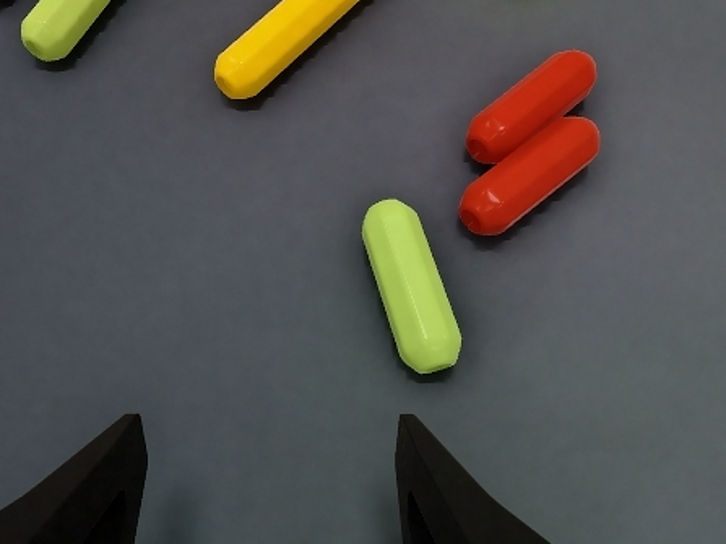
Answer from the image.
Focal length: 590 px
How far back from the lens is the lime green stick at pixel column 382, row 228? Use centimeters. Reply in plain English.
I'd say 18.1 cm.
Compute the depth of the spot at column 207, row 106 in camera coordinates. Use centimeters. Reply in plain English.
Maybe 21.3 cm.
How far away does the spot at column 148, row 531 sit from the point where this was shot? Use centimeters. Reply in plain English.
Somewhere near 15.9 cm.
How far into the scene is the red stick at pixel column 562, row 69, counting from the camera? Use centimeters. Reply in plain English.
Approximately 20.7 cm.
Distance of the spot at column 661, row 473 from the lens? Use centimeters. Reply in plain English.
About 17.8 cm.
